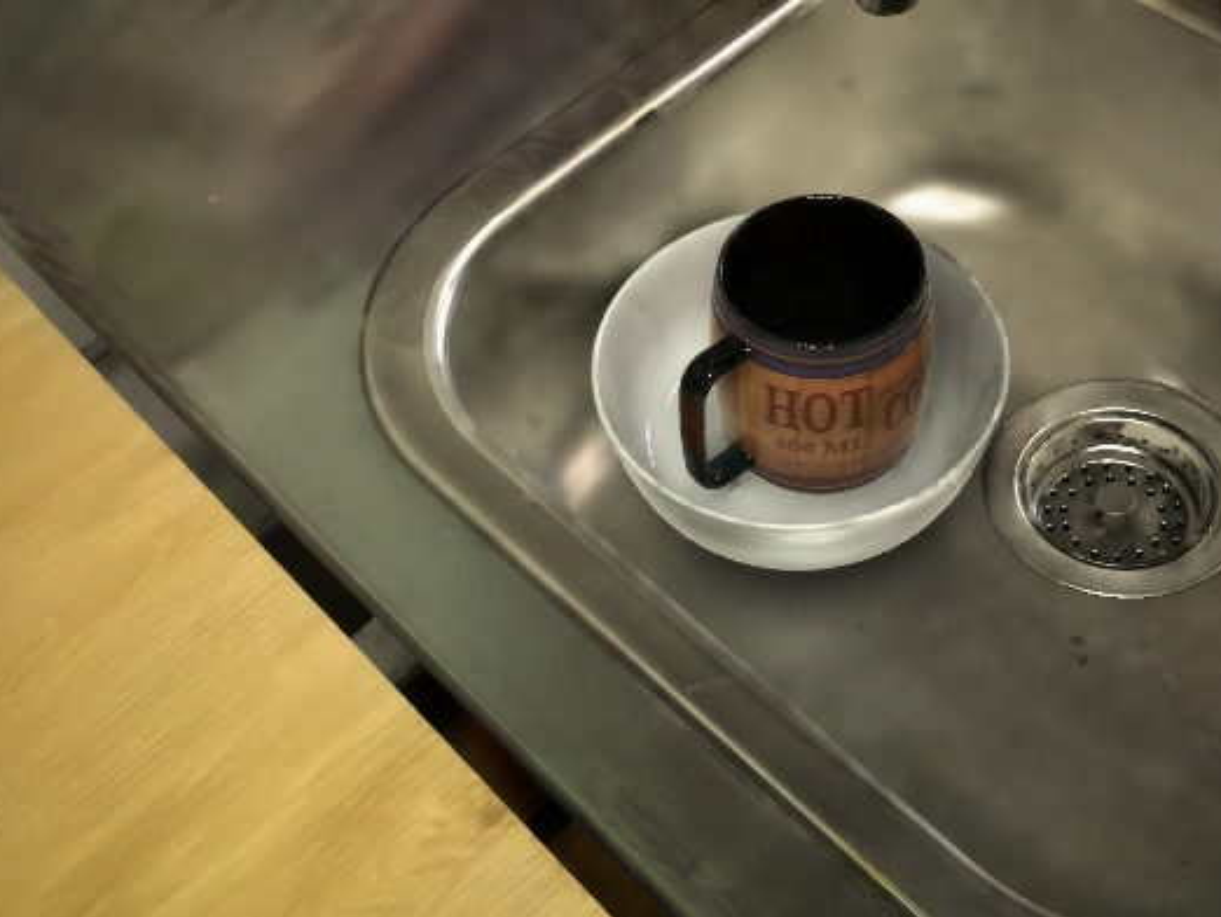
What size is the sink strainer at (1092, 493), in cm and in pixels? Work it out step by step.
Real span ≈ 8.2 cm
Opposite edges: (1022, 493), (1216, 493)
Apparent span = 1216 - 1022 = 194 px
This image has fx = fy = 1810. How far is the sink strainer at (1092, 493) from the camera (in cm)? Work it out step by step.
Depth = focal length * real span / apparent span = 1810 * 8.2 / 194 = 76.5 cm
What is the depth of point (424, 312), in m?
0.717
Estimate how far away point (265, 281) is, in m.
0.746
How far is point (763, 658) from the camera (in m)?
0.768
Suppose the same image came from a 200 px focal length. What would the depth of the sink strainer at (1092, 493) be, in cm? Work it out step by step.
Depth = focal length * real span / apparent span = 200 * 8.2 / 194 = 8.5 cm
